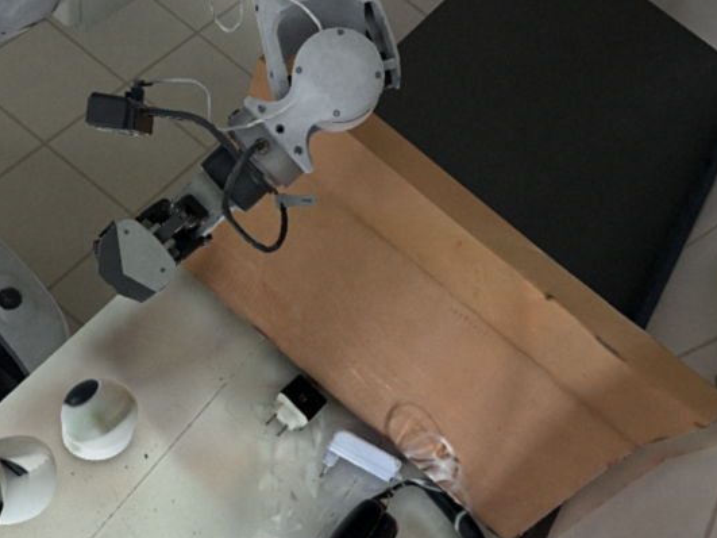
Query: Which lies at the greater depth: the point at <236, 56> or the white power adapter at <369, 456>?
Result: The point at <236, 56>
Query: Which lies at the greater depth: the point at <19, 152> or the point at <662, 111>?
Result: The point at <19, 152>
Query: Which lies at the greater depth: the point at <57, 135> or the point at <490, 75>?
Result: The point at <57, 135>
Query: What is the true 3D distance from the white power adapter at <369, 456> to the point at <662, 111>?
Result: ~103 centimeters
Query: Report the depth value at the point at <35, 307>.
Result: ~149 centimeters
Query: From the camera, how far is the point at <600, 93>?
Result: ~148 centimeters
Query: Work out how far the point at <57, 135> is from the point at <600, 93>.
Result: ~148 centimeters
